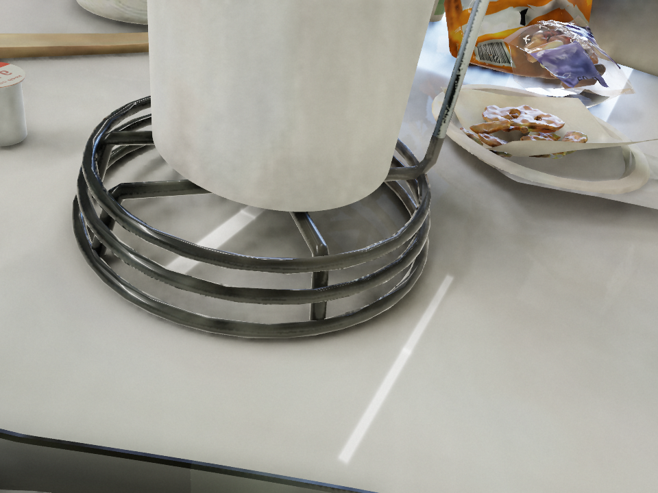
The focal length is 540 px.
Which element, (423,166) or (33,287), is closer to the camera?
(33,287)

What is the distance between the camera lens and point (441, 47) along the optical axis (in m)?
0.54

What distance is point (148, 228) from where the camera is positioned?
195 millimetres

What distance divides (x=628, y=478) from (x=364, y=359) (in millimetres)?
100

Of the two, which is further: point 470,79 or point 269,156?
point 470,79

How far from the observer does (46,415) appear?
0.17m

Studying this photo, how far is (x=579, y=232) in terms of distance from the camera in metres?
0.31

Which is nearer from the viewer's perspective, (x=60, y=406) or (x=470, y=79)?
(x=60, y=406)

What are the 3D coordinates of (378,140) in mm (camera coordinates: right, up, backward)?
(19, 41, -210)

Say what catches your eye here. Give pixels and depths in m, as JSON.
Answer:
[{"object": "black wire holder", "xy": [318, 293], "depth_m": 0.203}, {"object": "snack package", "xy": [552, 59], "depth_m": 0.454}, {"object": "paper plate", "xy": [639, 161], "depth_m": 0.361}, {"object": "wooden slotted spatula", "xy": [3, 44], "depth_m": 0.353}, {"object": "brown snack", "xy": [491, 116], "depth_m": 0.378}]

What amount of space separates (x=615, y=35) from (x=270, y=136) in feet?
1.83

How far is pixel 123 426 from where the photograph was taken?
0.17m

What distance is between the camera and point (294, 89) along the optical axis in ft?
0.59

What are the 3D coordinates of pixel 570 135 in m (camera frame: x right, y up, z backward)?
(0.172, 0.079, -0.383)

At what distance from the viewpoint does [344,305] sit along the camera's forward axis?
0.23 metres

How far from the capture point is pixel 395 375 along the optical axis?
0.20 meters

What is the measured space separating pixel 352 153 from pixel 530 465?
0.13m

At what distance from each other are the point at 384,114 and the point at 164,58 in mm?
81
